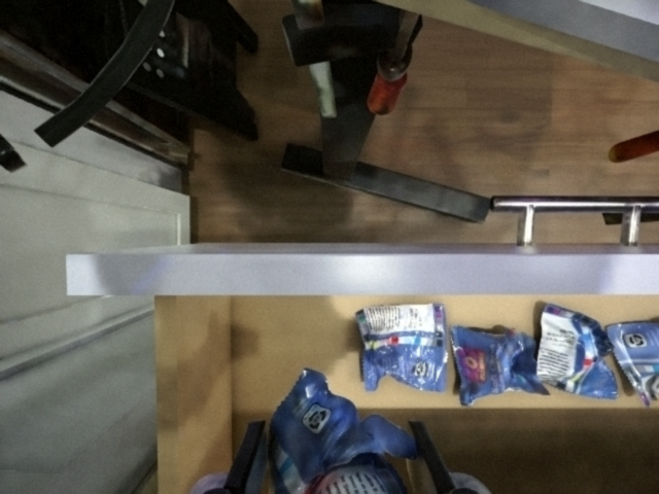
Range to the crumpled sachet at 309,429? -> It's about 0.117 m away.
What is the distance between the camera and the blue white sachet at 566,355? -> Estimated at 0.245 m.
Measure how far the crumpled sachet at 309,429 and point 625,337 are from each other. -> Best guess: 0.297 m.
What's the depth of point 545,409 in this frame? -> The camera is 0.266 m from point 545,409.
What's the depth to point 261,154? -> About 1.013 m from the camera.
is point 656,482 further away than 0.16 m from cam
Yes or no? -> Yes.
In terms of distance to the camera, which is greater: point 514,295 or point 436,104? -> point 436,104
